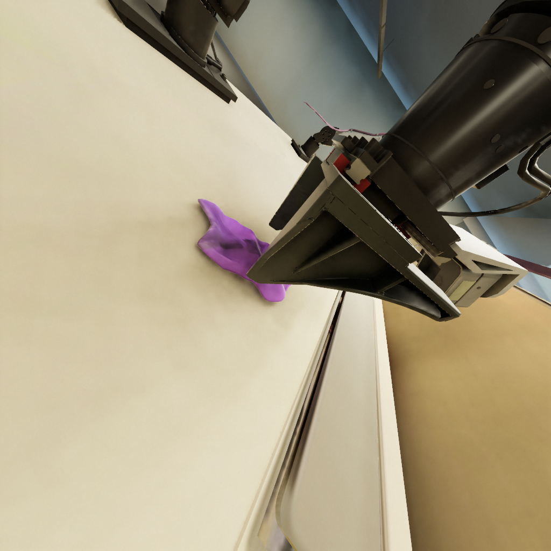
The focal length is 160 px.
8 inches — is point column 353, row 288 closer than that to the camera?
=> yes
Point column 389, row 283 vs point column 243, row 298: is the first one nearer the camera?
=> yes
I'm trying to tell which is farther from the camera, point column 257, row 118 or point column 59, row 249. Tell me briefly.
=> It would be point column 257, row 118.
